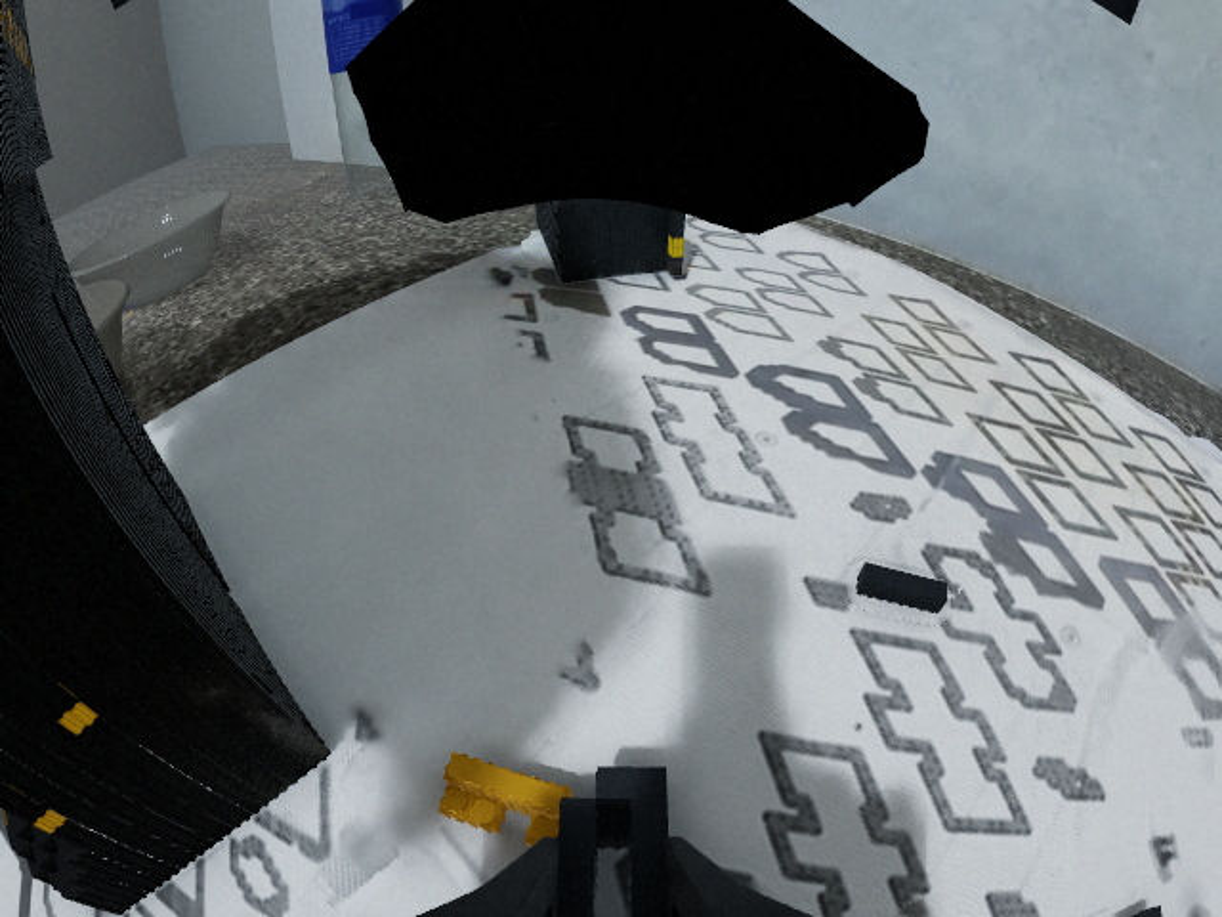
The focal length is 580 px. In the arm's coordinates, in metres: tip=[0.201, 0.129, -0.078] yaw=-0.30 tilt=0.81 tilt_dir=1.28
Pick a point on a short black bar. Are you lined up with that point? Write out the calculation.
Short black bar: at (902, 583)
Going straight down, the gripper lands at: (612, 873)
Gap right in the image ≈ 0.088 m
Gap up in the image ≈ 0.075 m
Image right, in the arm's axes = (cos(yaw), sin(yaw)) = (cos(-0.30), sin(-0.30)) = (0.955, -0.296)
Image up, in the arm's axes = (-sin(yaw), cos(yaw)) = (0.296, 0.955)
Move = gap right * image right + gap up * image up = 0.088 * (0.955, -0.296) + 0.075 * (0.296, 0.955) = (0.106, 0.046) m
Target = tip + move = (0.201, 0.129) + (0.106, 0.046) = (0.307, 0.175) m
Length of the move = sqrt(0.106^2 + 0.046^2) = 0.116 m
Lined up (within 0.02 m)? 0.116 >= 0.02, so no
